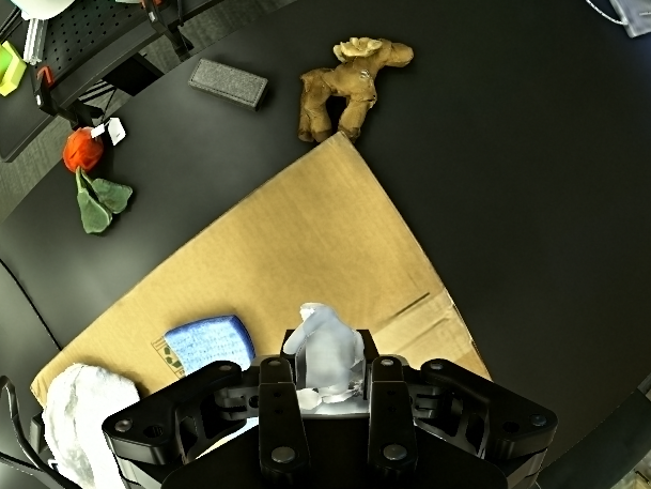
**Question:** what is distance of the spot at (x=133, y=428) to the camera
Report lengths in centimetres. No need to be exact.
**Answer:** 7 cm.

**Question:** What distance is the dark grey duster at pixel (x=221, y=80) from the camera at, in centimetres? No need to be exact.
**Answer:** 46 cm.

**Question:** Compare the spot at (x=350, y=300) with the emergency stop box at pixel (x=0, y=60): which one is closer to the camera?
**Answer:** The spot at (x=350, y=300).

